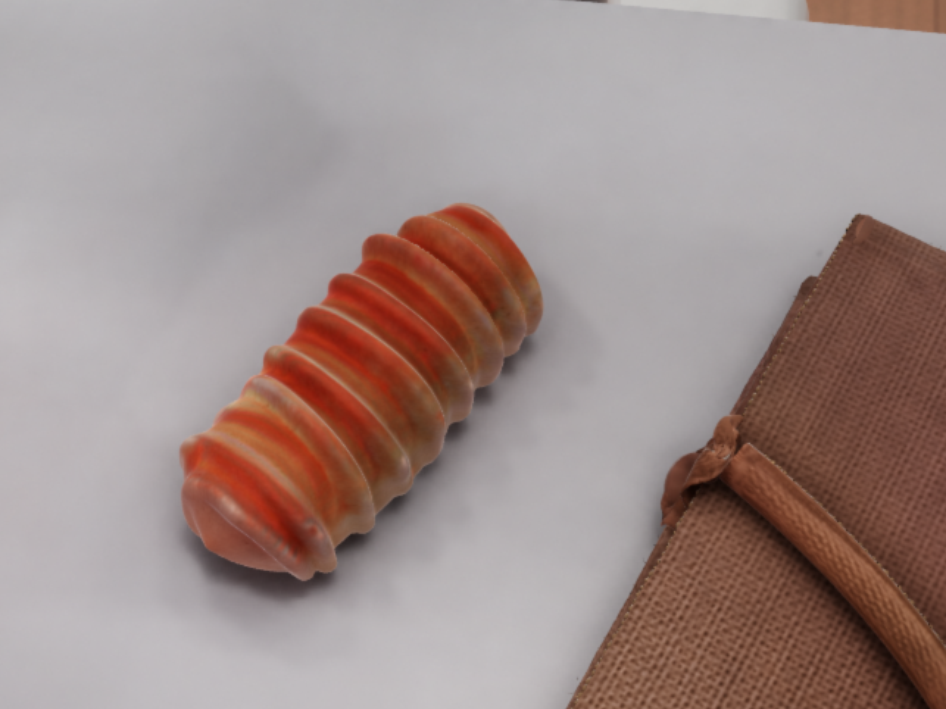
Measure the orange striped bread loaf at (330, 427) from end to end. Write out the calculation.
True size ≈ 14.0 cm
Endpoints: (216, 554), (507, 231)
Size in the image = √((507 - 216)² + (554 - 231)²) = 435 px
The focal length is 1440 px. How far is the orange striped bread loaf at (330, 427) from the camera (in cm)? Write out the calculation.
Depth = focal length · true size / size in the image = 1440 · 14.0 / 435 = 46.3 cm
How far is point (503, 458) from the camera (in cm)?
47.1
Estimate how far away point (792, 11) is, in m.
1.22
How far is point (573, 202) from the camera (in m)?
0.54
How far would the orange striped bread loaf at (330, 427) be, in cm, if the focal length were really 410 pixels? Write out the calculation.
Depth = focal length · true size / size in the image = 410 · 14.0 / 435 = 13.2 cm
